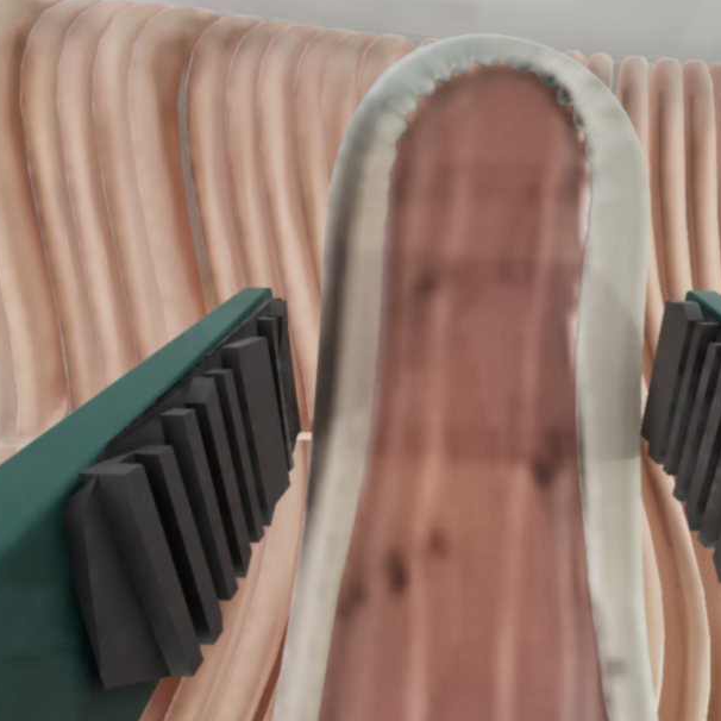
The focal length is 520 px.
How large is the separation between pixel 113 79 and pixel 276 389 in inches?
4.16

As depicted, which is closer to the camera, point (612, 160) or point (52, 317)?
point (612, 160)

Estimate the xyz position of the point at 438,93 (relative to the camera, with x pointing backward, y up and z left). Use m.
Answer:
(-0.086, 0.045, -0.014)

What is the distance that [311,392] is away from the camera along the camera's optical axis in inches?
5.31

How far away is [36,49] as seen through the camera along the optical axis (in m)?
0.136

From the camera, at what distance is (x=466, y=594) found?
73 mm

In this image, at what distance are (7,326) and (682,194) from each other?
0.581 feet

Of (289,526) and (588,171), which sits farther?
(289,526)

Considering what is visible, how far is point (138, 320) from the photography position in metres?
0.138

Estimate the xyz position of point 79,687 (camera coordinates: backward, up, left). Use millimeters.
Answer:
(-41, -23, 20)

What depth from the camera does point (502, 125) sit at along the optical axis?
0.084 metres

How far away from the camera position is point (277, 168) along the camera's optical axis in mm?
133

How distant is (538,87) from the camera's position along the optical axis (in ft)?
0.279

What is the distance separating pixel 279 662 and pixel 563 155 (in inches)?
5.01

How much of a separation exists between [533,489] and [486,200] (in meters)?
0.047

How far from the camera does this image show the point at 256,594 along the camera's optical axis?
12.1 cm

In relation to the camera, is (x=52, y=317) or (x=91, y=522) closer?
(x=91, y=522)

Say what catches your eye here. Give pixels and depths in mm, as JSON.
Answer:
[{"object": "pink insole", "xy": [500, 664], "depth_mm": 70}]
